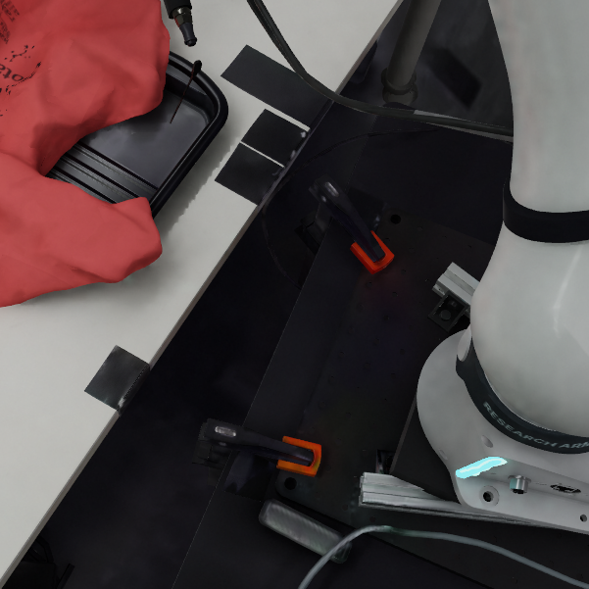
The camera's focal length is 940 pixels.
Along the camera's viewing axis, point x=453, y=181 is 38.0 in out.
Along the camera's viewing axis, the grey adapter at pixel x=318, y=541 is 31.5 in out.
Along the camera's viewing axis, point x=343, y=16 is 39.2 in out.
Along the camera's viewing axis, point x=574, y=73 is 16.5 in out.
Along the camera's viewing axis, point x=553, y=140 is 17.4 in out.
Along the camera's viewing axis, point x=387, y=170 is 37.9 in out.
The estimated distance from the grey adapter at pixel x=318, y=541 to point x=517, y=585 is 6.8 in.
